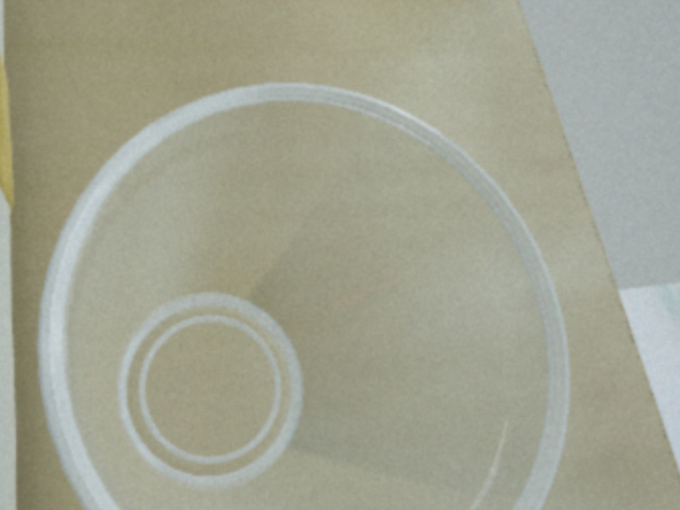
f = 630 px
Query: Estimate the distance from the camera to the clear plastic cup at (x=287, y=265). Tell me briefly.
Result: Maybe 18.6 cm.
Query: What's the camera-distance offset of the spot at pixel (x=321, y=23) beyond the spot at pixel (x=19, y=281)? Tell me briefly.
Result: 7.5 cm more distance.
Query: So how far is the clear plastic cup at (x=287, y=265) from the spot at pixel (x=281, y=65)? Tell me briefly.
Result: Around 11.1 cm, point to point.
